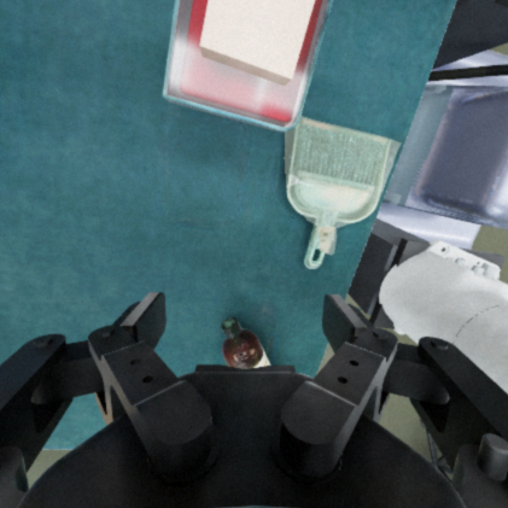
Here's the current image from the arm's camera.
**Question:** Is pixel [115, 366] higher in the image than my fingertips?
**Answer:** No.

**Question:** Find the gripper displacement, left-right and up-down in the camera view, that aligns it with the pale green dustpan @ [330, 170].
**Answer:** Right 118 mm, then up 85 mm.

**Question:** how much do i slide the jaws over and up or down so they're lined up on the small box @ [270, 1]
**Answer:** Right 14 mm, then up 158 mm.

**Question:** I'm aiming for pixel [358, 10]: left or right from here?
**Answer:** Right.

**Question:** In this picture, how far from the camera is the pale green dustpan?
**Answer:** 372 mm.

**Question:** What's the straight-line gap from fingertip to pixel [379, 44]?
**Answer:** 396 mm.

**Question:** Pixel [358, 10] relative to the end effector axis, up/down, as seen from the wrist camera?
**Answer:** Up 280 mm.

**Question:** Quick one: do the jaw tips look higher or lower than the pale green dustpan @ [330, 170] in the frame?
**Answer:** Lower.

